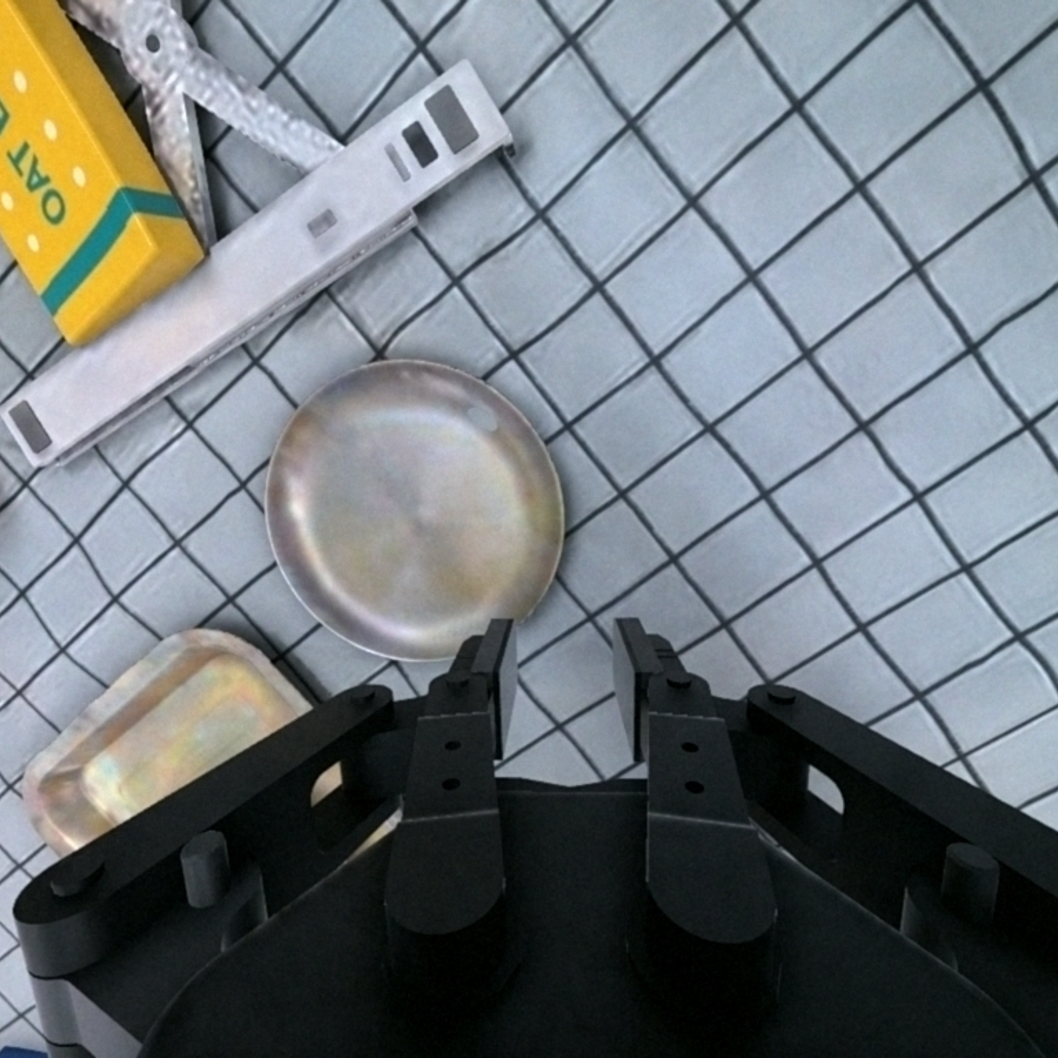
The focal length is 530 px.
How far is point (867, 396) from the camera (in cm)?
21.6
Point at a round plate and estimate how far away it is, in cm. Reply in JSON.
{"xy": [433, 550], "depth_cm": 25.1}
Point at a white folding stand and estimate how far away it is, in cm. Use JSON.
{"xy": [325, 236], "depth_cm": 21.3}
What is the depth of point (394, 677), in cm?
27.0
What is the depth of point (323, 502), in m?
0.252
